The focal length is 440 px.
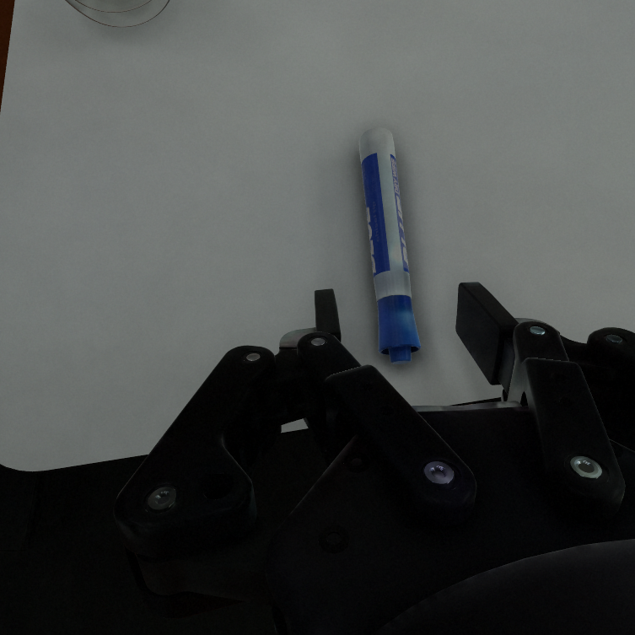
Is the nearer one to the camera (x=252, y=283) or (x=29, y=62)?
(x=252, y=283)

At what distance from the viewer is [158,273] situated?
0.732 ft

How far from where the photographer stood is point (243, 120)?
0.821ft

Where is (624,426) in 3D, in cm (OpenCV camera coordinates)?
(8.4, 3.0, 12.2)

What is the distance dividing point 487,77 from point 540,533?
26.2 cm

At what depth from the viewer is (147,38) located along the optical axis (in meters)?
0.270

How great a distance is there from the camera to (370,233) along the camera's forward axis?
0.702 feet

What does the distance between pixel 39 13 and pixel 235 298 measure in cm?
23.8

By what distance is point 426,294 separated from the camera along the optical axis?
21.7 centimetres

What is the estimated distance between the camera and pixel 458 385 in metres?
0.203

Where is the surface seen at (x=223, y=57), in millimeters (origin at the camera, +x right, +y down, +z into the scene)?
(-57, -157, 264)

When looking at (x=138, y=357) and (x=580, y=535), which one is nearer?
(x=580, y=535)

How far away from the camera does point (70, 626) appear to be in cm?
72.4

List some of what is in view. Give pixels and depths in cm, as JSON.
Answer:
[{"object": "blue marker", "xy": [389, 199], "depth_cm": 21.3}]

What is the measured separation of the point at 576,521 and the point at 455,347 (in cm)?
13.8

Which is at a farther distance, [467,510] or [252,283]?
[252,283]

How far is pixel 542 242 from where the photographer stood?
22.4cm

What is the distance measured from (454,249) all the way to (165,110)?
181 millimetres
